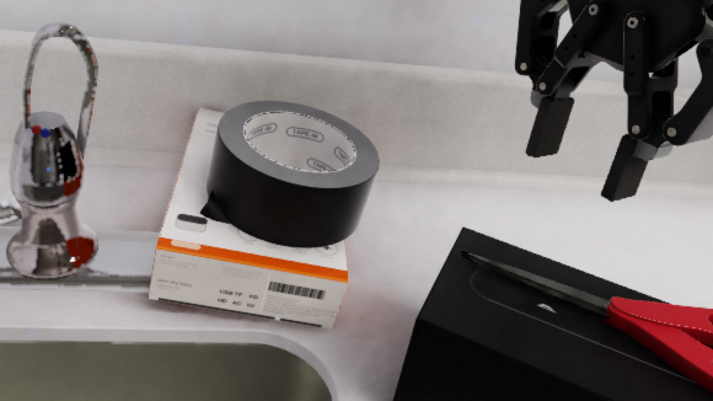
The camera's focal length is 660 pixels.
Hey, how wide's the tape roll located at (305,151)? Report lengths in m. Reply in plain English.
Probably around 0.11 m.
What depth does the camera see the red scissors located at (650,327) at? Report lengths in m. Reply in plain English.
About 0.35 m.
